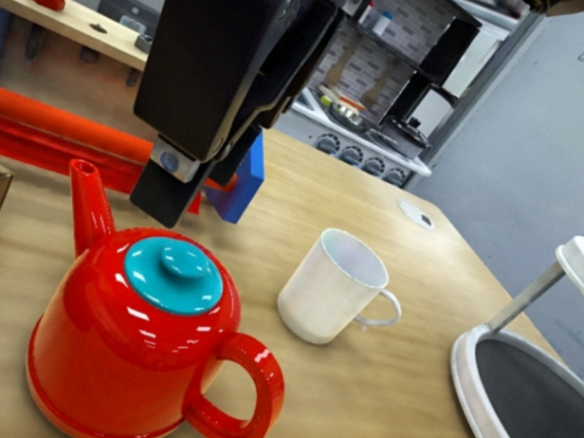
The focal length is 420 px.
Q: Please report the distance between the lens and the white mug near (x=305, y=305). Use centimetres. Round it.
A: 37 cm
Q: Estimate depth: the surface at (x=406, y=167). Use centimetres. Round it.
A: 108 cm
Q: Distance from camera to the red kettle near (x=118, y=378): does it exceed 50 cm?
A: no
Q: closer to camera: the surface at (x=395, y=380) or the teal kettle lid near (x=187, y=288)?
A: the teal kettle lid near (x=187, y=288)
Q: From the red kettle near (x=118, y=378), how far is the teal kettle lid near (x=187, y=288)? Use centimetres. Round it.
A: 5 cm
